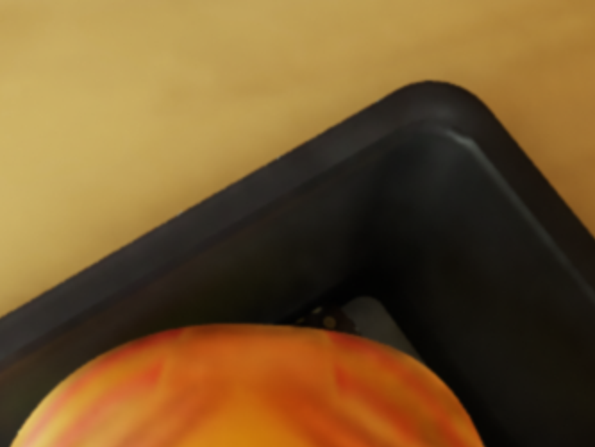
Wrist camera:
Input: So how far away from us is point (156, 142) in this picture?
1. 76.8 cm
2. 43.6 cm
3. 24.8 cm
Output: 3
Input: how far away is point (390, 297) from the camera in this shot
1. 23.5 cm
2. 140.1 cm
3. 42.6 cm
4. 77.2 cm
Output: 1
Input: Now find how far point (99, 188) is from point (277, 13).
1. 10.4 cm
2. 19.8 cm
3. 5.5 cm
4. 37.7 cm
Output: 3
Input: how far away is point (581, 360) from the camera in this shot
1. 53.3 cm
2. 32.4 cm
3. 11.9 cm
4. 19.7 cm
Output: 4
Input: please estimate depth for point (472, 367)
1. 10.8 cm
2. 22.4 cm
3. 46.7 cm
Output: 2
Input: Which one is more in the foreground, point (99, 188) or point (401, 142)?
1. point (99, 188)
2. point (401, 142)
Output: 2
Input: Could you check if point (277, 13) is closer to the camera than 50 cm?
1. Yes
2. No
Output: 1
